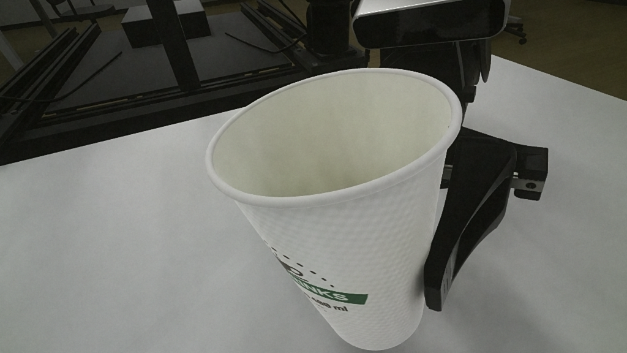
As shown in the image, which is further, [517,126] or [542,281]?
[517,126]

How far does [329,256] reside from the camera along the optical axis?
0.086m

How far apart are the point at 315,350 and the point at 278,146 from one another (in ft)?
0.533

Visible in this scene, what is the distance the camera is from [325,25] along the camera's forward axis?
525 mm

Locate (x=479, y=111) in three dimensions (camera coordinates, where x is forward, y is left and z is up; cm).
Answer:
(45.5, -26.1, 10.1)

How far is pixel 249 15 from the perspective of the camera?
106.3 centimetres

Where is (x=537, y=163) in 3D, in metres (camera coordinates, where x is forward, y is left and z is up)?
(0.139, -0.107, 0.006)

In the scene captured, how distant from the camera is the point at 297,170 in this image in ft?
0.493

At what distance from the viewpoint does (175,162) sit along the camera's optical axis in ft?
1.333

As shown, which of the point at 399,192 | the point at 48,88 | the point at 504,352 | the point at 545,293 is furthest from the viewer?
the point at 48,88

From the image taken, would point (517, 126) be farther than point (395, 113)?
Yes

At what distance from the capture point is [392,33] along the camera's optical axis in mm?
154

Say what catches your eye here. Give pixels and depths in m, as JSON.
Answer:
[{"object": "white paper cup", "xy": [353, 217], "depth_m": 0.074}, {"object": "dark wire", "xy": [245, 42], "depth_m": 0.808}]

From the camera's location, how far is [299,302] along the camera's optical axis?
0.798 ft

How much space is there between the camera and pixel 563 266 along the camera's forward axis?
25.2cm

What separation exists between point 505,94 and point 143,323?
0.589m

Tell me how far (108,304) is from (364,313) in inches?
9.80

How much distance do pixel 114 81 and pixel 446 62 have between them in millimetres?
738
